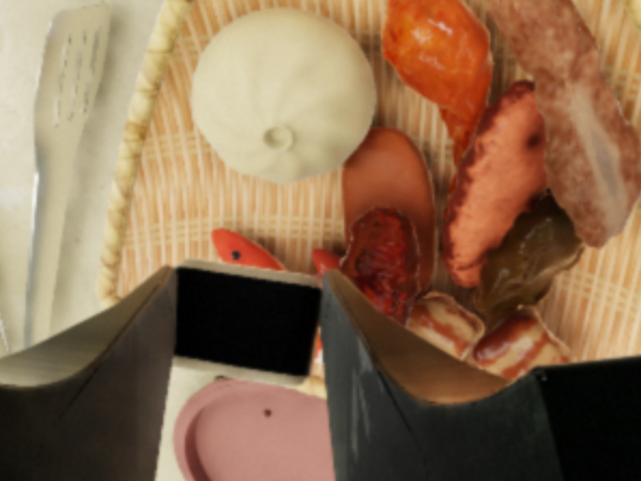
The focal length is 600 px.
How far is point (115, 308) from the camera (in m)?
0.11
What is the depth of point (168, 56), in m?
0.19
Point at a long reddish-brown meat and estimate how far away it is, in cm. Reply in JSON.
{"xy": [592, 194], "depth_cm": 14.2}
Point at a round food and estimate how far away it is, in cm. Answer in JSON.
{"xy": [287, 95], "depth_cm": 16.6}
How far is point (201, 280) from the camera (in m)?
0.15
